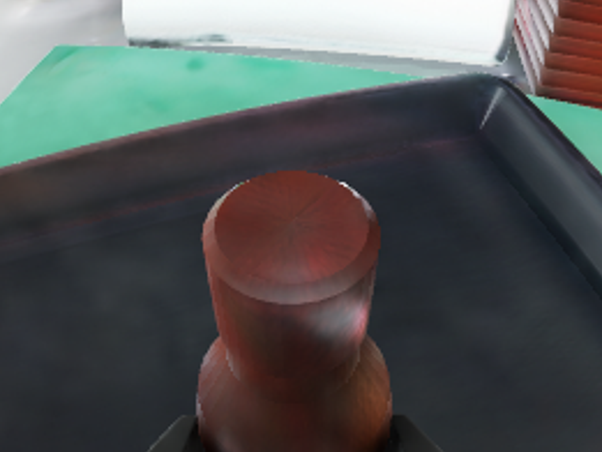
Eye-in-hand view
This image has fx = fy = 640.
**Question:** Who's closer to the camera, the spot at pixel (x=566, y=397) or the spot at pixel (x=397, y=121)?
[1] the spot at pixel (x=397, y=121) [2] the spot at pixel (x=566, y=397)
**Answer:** [2]

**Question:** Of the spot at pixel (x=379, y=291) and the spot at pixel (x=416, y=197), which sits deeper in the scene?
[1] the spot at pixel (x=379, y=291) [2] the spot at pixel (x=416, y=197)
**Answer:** [2]

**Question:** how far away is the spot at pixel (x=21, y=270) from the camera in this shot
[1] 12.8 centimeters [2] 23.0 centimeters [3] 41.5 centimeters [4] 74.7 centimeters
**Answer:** [2]

